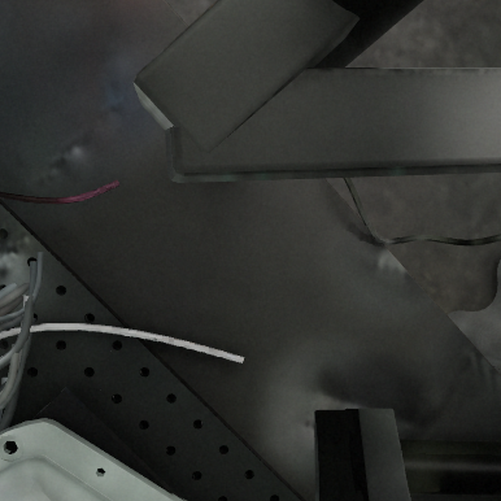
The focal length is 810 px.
(1) Where is pixel (149, 329) left-right relative to the gripper fingers, and how far? Reply in plain English.
Solution: Close to 12.1 centimeters to the left.
(2) The gripper needs to line up with the dark olive-green cylinder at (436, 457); what side-to-side move does that take? Reply in plain English.
Solution: 7.7 centimeters to the right, approximately.
(3) Along the approach direction, how far must the gripper still advance to reach the dark olive-green cylinder? Reply in plain English.
Solution: About 36.5 centimeters, forward only.
